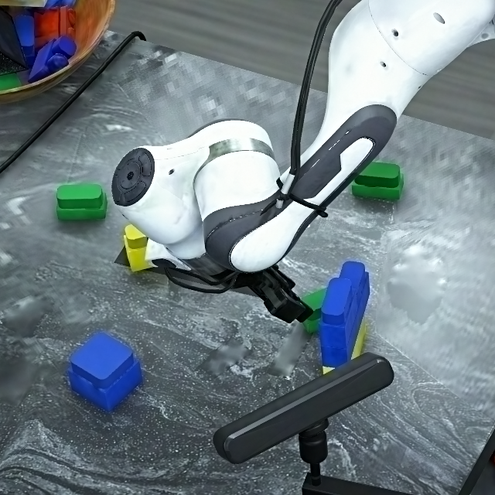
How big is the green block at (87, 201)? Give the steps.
Actual size ≈ 6.6 cm
Edge pixels: (57, 201), (107, 201)
Size in pixels = 107 − 57 = 50 px
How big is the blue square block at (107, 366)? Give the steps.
Actual size ≈ 8.7 cm
Edge pixels: (80, 394), (128, 346)
Size in pixels = √((128 − 80)² + (394 − 346)²) = 68 px
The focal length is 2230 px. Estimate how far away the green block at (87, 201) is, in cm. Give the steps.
Distance = focal length × actual size ÷ size in pixels = 2230 × 6.6 ÷ 50 = 294.4 cm
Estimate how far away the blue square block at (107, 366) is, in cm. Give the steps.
Distance = focal length × actual size ÷ size in pixels = 2230 × 8.7 ÷ 68 = 285.3 cm
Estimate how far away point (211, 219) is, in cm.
241.0
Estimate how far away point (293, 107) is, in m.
3.037
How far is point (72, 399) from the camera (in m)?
2.714
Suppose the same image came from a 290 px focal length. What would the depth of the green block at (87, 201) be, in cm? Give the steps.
Distance = focal length × actual size ÷ size in pixels = 290 × 6.6 ÷ 50 = 38.3 cm
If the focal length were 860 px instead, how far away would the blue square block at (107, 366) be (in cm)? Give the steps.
Distance = focal length × actual size ÷ size in pixels = 860 × 8.7 ÷ 68 = 110.0 cm
